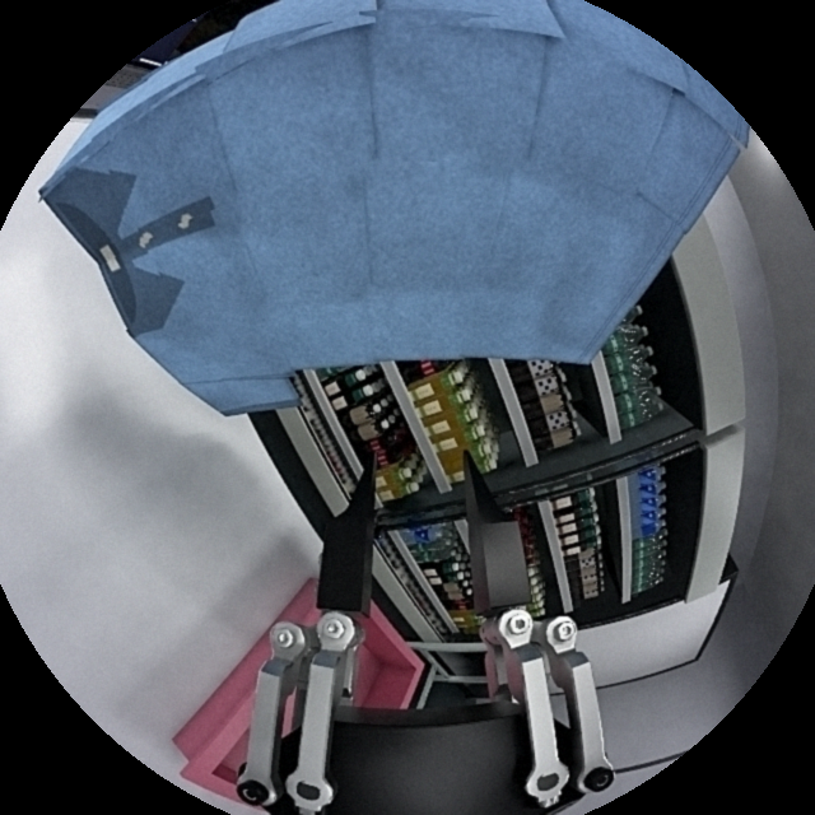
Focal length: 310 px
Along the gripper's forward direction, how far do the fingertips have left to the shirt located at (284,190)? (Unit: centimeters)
10.5 cm
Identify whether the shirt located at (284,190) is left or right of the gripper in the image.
left
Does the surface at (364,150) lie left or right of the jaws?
left
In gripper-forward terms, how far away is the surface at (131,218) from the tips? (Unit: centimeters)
9.3 cm
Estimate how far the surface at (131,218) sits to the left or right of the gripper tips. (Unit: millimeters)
left by 180 mm
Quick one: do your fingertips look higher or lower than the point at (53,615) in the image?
higher
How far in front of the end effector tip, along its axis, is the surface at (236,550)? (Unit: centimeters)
2.5 cm
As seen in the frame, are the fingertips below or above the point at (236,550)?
above
